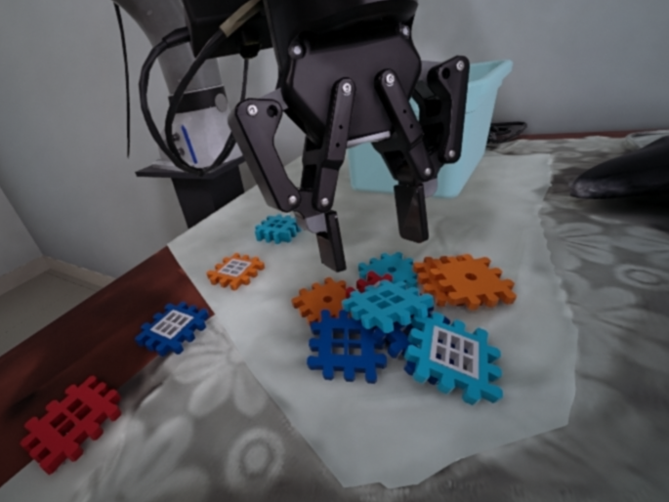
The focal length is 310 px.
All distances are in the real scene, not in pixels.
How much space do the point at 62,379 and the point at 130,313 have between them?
0.228 feet

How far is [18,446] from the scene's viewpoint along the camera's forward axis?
153 mm

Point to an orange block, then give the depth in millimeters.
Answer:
[463, 282], 245 millimeters

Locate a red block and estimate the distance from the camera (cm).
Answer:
[104,400], 17.2 cm

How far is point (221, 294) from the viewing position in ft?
0.878

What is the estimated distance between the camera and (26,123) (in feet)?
3.751

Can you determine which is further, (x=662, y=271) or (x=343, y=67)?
(x=662, y=271)

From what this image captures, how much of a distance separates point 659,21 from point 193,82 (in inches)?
27.02

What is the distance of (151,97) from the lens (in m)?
0.841

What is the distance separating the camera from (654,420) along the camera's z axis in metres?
0.178

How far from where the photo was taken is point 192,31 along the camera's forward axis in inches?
7.29

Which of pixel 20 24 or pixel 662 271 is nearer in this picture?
pixel 662 271

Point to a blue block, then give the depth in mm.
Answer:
(160,339), 214 mm

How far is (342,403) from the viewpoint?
0.593 ft

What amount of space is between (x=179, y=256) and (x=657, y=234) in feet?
1.443

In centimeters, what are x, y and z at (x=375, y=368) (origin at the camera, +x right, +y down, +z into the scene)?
(2.0, 7.2, 20.1)

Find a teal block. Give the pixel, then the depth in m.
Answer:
(383, 307), 0.219 m

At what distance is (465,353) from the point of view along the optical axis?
20.3 centimetres

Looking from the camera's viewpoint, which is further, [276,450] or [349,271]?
[349,271]

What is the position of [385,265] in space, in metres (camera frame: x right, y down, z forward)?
(0.037, 0.012, 0.284)

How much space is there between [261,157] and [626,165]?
1.102 feet
